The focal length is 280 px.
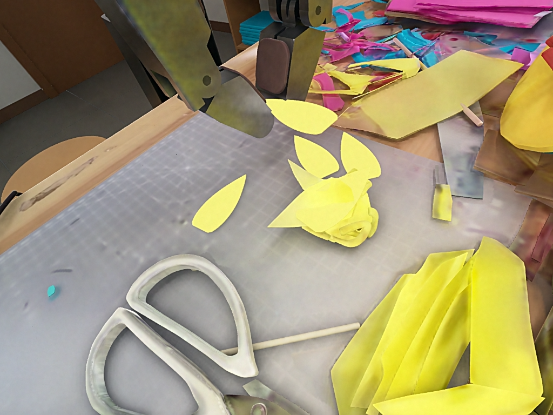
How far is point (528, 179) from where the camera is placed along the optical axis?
182mm

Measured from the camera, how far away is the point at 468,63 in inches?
9.34

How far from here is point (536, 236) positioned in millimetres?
160

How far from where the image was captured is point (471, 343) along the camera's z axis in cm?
11.9

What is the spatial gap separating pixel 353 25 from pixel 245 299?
330mm

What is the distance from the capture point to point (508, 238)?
0.164 m

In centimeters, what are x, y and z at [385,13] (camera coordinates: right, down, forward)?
(13.1, -23.4, 33.5)

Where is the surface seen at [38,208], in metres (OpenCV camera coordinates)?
(-0.217, 0.001, 0.252)

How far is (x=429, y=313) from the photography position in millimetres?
135

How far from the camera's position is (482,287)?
13.4cm

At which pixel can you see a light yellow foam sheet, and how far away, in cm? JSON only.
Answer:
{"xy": [432, 86], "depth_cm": 24.3}

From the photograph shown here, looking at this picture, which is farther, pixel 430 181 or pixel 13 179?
pixel 13 179

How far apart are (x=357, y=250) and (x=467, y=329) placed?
0.220 ft

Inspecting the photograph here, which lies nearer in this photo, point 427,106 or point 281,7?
point 281,7

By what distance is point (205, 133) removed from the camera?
0.920ft

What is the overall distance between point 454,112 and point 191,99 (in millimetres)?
205

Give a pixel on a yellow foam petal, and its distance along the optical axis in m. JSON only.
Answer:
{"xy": [312, 119], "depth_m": 0.171}

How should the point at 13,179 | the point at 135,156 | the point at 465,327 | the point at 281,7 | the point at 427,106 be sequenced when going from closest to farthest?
the point at 465,327 → the point at 281,7 → the point at 427,106 → the point at 135,156 → the point at 13,179

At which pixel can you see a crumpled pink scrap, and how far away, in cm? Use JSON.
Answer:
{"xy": [376, 46], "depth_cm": 30.6}

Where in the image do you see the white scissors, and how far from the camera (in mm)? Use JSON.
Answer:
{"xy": [98, 395], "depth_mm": 139}

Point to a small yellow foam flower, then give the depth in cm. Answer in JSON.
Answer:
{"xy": [355, 226], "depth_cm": 16.5}

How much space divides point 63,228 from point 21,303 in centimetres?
6.2
